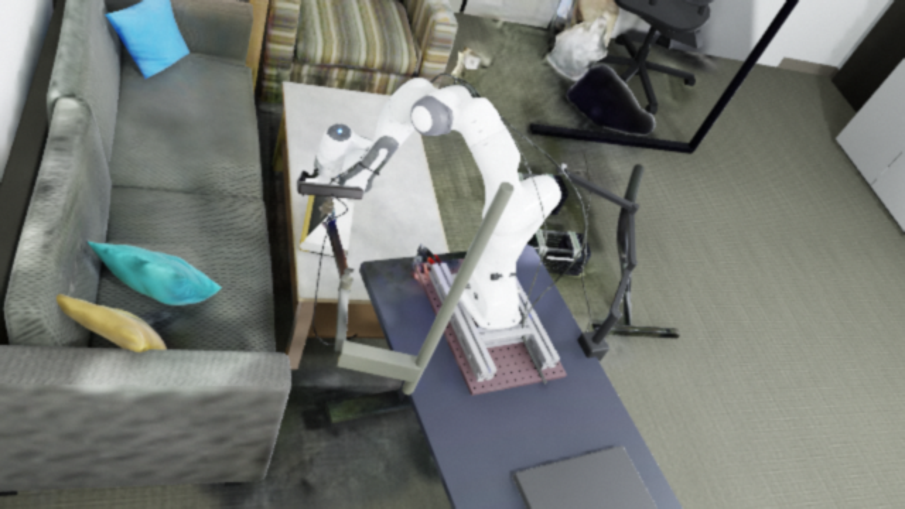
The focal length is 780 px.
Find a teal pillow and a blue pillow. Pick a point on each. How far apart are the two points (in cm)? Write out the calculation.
Teal pillow: pixel (146, 270), depth ≈ 209.4 cm
Blue pillow: pixel (149, 31), depth ≈ 290.2 cm
Gap in the image plane ≈ 92.5 cm
Depth gap = 290.2 − 209.4 = 80.8 cm
Distance = √(gap in the image plane² + depth gap²) = √(92.5² + 80.8²) = 122.8 cm
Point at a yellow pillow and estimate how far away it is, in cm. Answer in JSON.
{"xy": [136, 328], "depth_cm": 195.6}
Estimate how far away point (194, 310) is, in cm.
234.3
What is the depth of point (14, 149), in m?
2.332
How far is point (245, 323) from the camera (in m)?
2.372
